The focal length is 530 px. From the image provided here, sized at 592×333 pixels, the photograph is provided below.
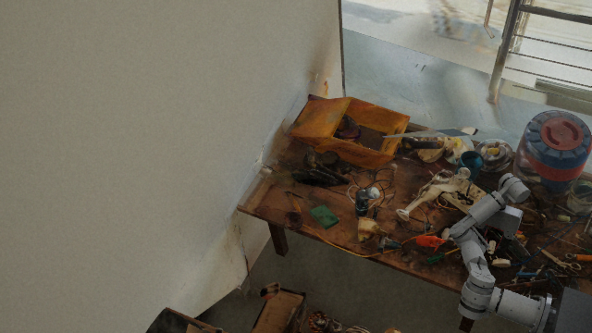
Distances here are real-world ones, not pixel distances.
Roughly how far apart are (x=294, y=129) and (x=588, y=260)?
1577 mm

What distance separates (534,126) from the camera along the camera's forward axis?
2441mm

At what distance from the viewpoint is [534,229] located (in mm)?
2406

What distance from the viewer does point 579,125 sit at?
2.41 meters

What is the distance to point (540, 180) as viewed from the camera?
246.2 centimetres

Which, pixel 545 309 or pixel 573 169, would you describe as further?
pixel 573 169

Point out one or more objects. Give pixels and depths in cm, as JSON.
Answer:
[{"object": "water jug", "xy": [541, 163], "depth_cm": 239.7}]

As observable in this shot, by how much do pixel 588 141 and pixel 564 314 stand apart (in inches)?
40.40

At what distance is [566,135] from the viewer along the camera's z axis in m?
2.38

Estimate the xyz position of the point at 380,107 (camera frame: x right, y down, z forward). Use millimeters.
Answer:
(442, -306, 2753)

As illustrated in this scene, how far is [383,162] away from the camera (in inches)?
103.71

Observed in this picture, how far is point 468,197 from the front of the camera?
2548 mm

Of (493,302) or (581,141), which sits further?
(581,141)

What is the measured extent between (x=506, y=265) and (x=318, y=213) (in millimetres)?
884

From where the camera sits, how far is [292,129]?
2991 mm

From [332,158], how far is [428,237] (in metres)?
0.65

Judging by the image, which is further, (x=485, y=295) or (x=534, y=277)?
(x=534, y=277)

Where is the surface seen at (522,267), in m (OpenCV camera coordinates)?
(1.003, 0.449, 2.340)
